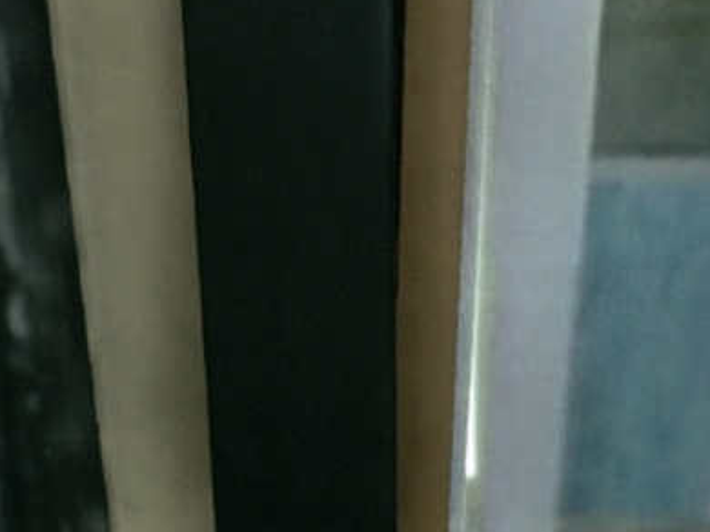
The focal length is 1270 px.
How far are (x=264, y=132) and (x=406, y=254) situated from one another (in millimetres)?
36

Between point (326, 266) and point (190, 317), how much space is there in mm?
39

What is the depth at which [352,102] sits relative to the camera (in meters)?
0.122

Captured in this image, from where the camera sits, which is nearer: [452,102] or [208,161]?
[208,161]

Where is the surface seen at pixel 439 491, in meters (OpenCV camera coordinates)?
(0.011, 0.029, 0.164)

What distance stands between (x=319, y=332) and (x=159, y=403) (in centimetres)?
4.3

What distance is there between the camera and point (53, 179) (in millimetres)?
174

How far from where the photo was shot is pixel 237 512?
0.137 meters

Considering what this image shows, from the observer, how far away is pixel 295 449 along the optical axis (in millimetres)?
135

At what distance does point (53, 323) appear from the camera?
0.181 m

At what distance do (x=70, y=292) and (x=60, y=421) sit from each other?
20mm

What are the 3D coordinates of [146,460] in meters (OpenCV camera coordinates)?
(-0.028, 0.026, 0.168)

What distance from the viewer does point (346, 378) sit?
0.132 metres

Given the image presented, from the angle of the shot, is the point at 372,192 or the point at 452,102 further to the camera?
the point at 452,102

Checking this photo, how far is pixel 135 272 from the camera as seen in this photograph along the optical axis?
0.159 m

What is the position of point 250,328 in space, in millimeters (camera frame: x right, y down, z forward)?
(-11, 6, 130)

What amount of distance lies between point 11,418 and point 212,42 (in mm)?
87

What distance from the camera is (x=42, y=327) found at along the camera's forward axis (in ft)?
0.594

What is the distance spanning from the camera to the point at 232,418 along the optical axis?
0.133 metres

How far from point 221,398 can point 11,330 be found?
0.060m
